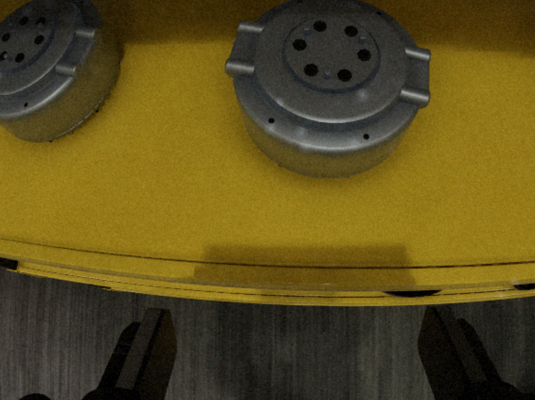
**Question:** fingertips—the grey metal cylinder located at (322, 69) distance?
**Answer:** 10.5 cm

